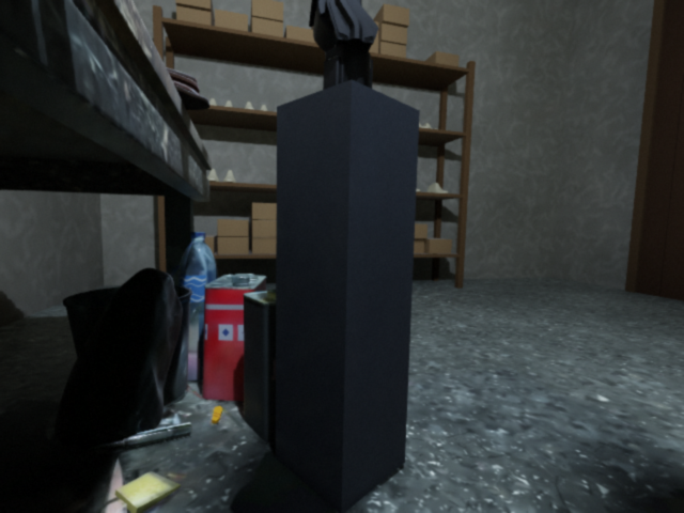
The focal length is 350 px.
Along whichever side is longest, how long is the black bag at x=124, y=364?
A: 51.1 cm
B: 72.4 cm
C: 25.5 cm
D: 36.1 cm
C
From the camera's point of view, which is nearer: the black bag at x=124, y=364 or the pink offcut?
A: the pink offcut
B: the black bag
A
